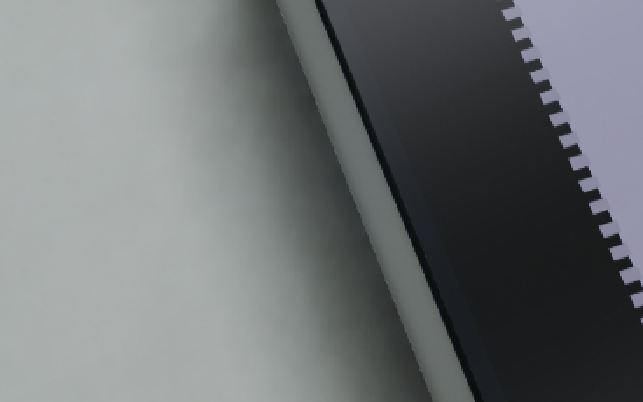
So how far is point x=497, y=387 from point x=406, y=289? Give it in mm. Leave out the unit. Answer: 19
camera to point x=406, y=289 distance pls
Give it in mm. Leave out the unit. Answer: 129
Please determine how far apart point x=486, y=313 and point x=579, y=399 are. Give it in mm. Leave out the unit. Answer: 10
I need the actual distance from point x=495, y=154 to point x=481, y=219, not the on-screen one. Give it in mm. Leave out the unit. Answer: 6
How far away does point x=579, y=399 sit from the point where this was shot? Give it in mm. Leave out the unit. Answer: 113
